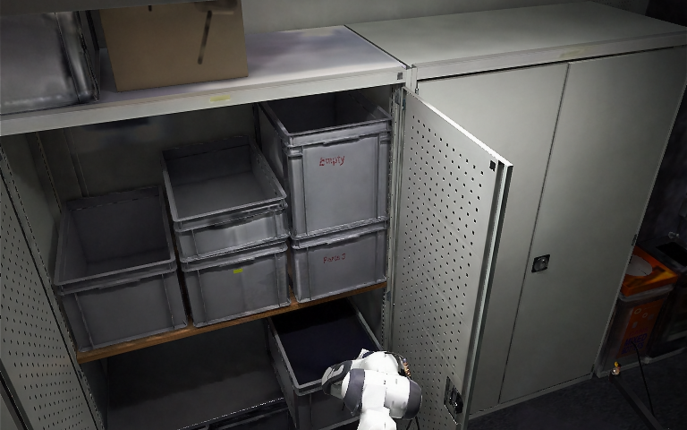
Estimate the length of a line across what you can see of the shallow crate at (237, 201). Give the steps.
Real size ~ 39.6 cm
Opposite edges: (170, 206), (278, 182)
Apparent size = sqrt((278 - 170)**2 + (206 - 182)**2) = 111 px
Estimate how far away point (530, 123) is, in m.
2.163
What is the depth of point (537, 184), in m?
2.344
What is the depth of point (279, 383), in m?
2.559
